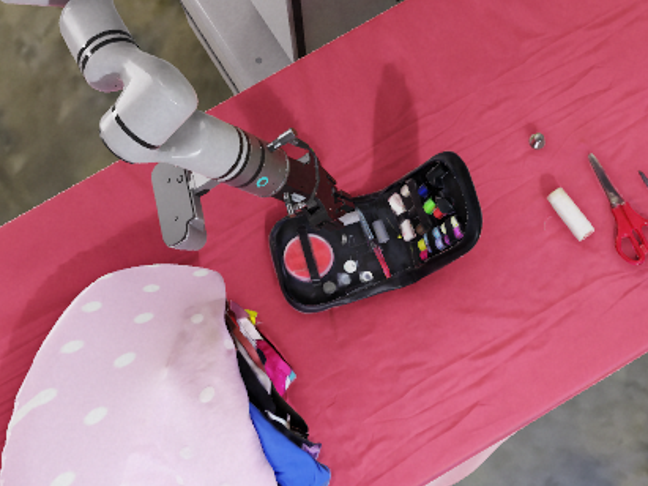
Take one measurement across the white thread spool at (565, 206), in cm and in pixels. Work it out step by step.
Physical span: about 6.5 cm
Opposite edges: (553, 190), (587, 236)
Apparent span = sqrt((587 - 553)^2 + (236 - 190)^2) = 57 px
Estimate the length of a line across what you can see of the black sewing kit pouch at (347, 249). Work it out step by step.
Physical span: about 25.7 cm
Opposite edges: (277, 279), (477, 197)
Apparent span = sqrt((477 - 277)^2 + (279 - 197)^2) = 216 px
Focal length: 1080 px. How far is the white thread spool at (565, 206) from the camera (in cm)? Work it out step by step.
Depth = focal length * physical span / apparent span = 1080 * 6.5 / 57 = 123.2 cm
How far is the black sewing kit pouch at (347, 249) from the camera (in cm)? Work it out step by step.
Depth = focal length * physical span / apparent span = 1080 * 25.7 / 216 = 128.5 cm
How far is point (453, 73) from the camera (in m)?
1.323
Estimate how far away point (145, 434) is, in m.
1.128
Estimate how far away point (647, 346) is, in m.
1.215
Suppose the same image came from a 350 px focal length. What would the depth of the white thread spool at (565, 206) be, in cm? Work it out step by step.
Depth = focal length * physical span / apparent span = 350 * 6.5 / 57 = 39.9 cm
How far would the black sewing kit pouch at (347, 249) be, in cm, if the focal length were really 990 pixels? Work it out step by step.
Depth = focal length * physical span / apparent span = 990 * 25.7 / 216 = 117.8 cm
